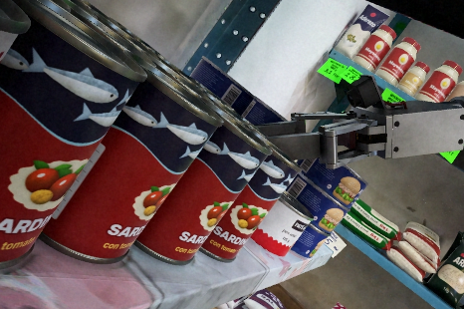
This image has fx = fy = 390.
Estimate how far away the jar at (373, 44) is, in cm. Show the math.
Actual size ≈ 7.4 cm
Opposite edges: (366, 40), (386, 54)
Size in the image = sqrt((386 - 366)^2 + (54 - 40)^2) = 24 px
Distance from the camera = focal length * actual size / size in the image = 390 * 7.4 / 24 = 120.2 cm
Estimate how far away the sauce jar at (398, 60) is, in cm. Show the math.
Actual size ≈ 14.4 cm
Opposite edges: (385, 80), (414, 39)
Size in the image = sqrt((414 - 385)^2 + (80 - 39)^2) = 50 px
Distance from the camera = focal length * actual size / size in the image = 390 * 14.4 / 50 = 112.3 cm
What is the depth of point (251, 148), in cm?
21.8
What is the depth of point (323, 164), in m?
0.433
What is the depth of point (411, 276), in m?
1.090
